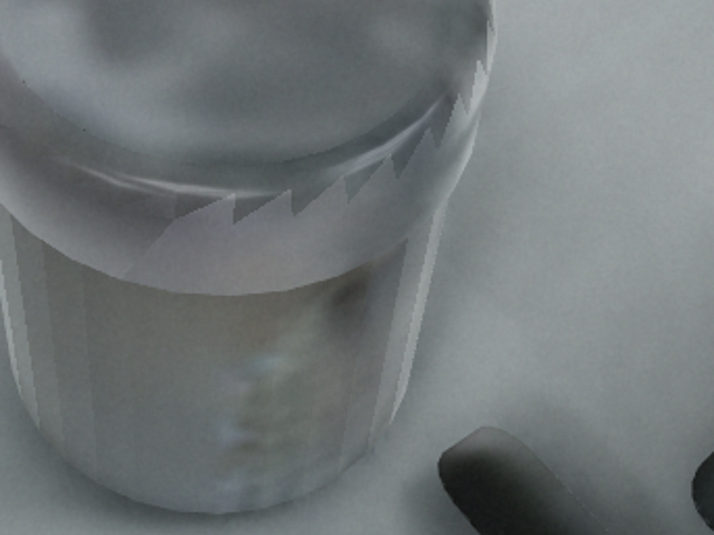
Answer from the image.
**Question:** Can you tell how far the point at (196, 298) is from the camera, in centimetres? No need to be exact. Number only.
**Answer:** 18

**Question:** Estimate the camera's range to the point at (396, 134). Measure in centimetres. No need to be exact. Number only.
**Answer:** 17

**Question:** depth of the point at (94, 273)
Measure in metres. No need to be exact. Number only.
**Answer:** 0.18

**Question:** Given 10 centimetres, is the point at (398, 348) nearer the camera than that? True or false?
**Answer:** false

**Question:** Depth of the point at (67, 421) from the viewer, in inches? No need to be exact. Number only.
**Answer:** 8

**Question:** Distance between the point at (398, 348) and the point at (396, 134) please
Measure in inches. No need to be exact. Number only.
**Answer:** 2

